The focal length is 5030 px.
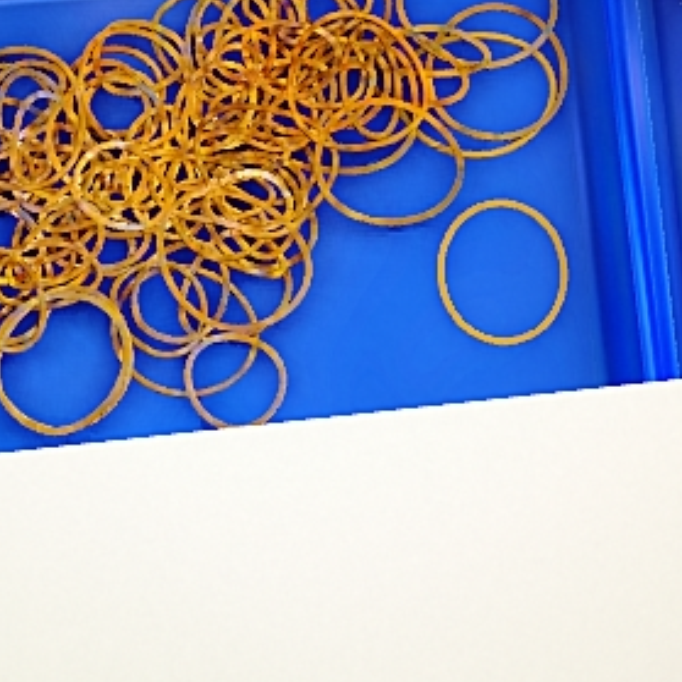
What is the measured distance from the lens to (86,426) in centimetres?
161.0

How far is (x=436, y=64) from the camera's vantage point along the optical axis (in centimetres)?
164.2

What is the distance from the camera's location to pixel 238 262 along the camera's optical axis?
5.308ft

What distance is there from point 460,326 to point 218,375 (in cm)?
8.0

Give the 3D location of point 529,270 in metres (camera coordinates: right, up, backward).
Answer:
(0.061, 0.023, -1.629)

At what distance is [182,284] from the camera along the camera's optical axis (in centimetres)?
162.2

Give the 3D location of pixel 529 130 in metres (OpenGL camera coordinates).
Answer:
(0.061, 0.068, -1.636)

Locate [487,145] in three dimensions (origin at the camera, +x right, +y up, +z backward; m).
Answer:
(0.048, 0.064, -1.638)

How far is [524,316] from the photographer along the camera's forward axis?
1626 millimetres

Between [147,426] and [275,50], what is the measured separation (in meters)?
0.130

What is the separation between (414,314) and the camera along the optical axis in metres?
1.624

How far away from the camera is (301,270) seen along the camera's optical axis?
1.625 m

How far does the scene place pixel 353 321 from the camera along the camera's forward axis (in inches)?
63.87

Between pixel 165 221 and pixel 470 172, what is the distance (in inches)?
4.02

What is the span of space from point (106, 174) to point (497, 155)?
12.8cm

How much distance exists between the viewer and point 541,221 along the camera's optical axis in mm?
1631
